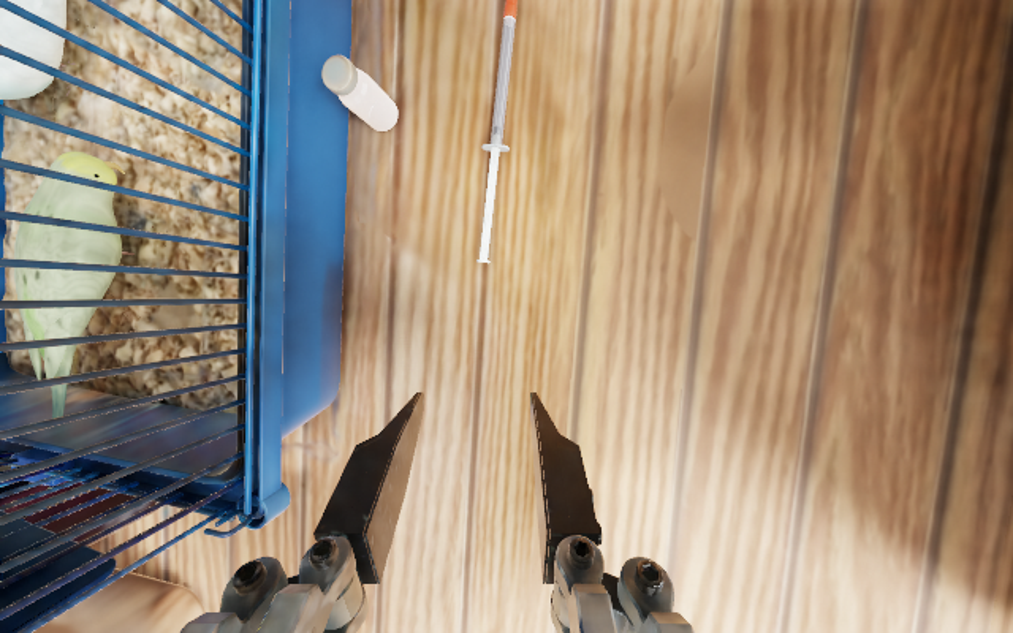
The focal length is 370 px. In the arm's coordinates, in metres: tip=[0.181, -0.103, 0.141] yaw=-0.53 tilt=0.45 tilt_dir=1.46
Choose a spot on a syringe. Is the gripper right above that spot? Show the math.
Syringe: at (485, 239)
Spot straight below the gripper: (522, 351)
Gap right in the picture ≈ -0.024 m
Gap up in the picture ≈ 0.075 m
Picture right, in the arm's axes = (cos(yaw), sin(yaw)) = (cos(-0.53), sin(-0.53)) = (0.863, -0.506)
Picture up, in the arm's axes = (-sin(yaw), cos(yaw)) = (0.506, 0.863)
Move = gap right × picture right + gap up × picture up = -0.024 × (0.863, -0.506) + 0.075 × (0.506, 0.863) = (0.017, 0.077) m
Target = tip + move = (0.181, -0.103) + (0.017, 0.077) = (0.198, -0.026) m
Distance to move = √(0.017² + 0.077²) = 0.079 m
Lined up (within 0.02 m)? 0.079 ≥ 0.02, so no
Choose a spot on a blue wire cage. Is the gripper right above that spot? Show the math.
Blue wire cage: at (274, 255)
Spot straight below the gripper: (522, 351)
Gap right in the picture ≈ -0.113 m
Gap up in the picture ≈ 0.059 m
Picture right, in the arm's axes = (cos(yaw), sin(yaw)) = (cos(-0.53), sin(-0.53)) = (0.863, -0.506)
Picture up, in the arm's axes = (-sin(yaw), cos(yaw)) = (0.506, 0.863)
Move = gap right × picture right + gap up × picture up = -0.113 × (0.863, -0.506) + 0.059 × (0.506, 0.863) = (-0.068, 0.108) m
Target = tip + move = (0.181, -0.103) + (-0.068, 0.108) = (0.113, 0.005) m
Distance to move = √((-0.068)² + 0.108²) = 0.128 m
Lined up (within 0.02 m)? 0.128 ≥ 0.02, so no
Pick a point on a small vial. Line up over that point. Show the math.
Small vial: at (344, 83)
Spot straight below the gripper: (522, 351)
Gap right in the picture ≈ -0.094 m
Gap up in the picture ≈ 0.159 m
Picture right, in the arm's axes = (cos(yaw), sin(yaw)) = (cos(-0.53), sin(-0.53)) = (0.863, -0.506)
Picture up, in the arm's axes = (-sin(yaw), cos(yaw)) = (0.506, 0.863)
Move = gap right × picture right + gap up × picture up = -0.094 × (0.863, -0.506) + 0.159 × (0.506, 0.863) = (-0.001, 0.185) m
Target = tip + move = (0.181, -0.103) + (-0.001, 0.185) = (0.180, 0.082) m
Distance to move = √((-0.001)² + 0.185²) = 0.185 m
Already lined up (within 0.02 m)? 0.185 ≥ 0.02, so no
